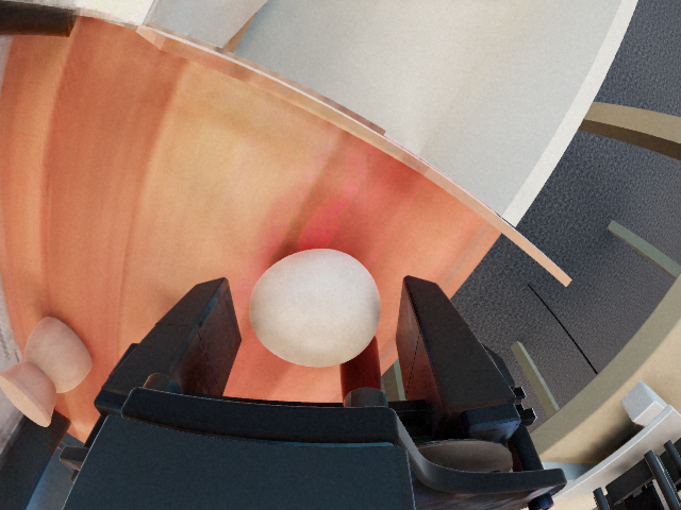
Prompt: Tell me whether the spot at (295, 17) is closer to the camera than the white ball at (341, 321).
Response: no

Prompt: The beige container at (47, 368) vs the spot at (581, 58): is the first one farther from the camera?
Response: yes

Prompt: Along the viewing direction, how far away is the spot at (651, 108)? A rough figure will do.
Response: 0.51 m

